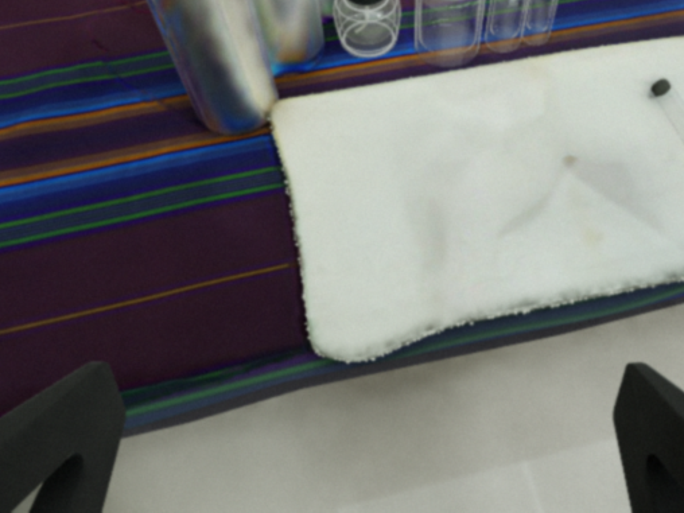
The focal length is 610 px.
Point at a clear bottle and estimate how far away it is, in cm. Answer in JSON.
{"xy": [443, 26], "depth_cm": 38.8}
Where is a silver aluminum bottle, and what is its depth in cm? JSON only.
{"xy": [240, 69], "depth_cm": 34.6}
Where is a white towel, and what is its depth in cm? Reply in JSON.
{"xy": [442, 193], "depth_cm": 35.3}
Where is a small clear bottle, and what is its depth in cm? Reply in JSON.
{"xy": [541, 16], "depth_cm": 40.5}
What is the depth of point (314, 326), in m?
0.311
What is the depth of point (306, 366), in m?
0.308
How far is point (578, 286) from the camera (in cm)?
32.2
